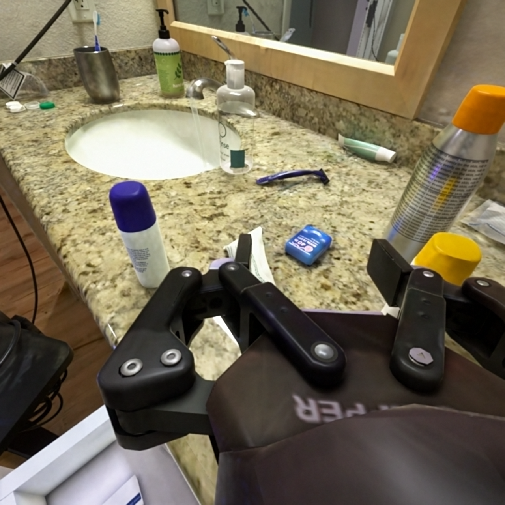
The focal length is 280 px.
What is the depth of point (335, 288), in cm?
31.3
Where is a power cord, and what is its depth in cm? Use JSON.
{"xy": [34, 282], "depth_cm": 97.0}
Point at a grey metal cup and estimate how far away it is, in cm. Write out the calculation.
Pixel: (96, 66)
Edges: (81, 79), (114, 67)
Size in the image = √((114 − 81)² + (79 − 67)²) = 35 px
Actual size ≈ 8.6 cm
Depth = focal length × actual size / size in the image = 280 × 8.6 / 35 = 68.8 cm
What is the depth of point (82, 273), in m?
0.320
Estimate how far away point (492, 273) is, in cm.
33.6
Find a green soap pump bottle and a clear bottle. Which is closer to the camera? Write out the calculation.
Green soap pump bottle: at (167, 57), depth ≈ 70.4 cm
Clear bottle: at (233, 152), depth ≈ 45.3 cm
Comparison: 45.3 < 70.4
Closer to the camera: clear bottle
